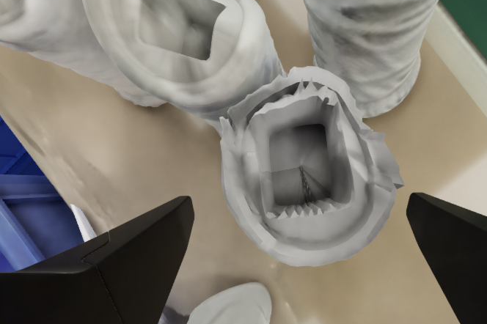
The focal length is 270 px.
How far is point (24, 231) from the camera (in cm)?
20.3
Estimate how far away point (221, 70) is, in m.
0.09
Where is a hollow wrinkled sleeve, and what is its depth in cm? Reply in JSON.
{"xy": [271, 182], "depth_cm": 10.7}
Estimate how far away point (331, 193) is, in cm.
10.7
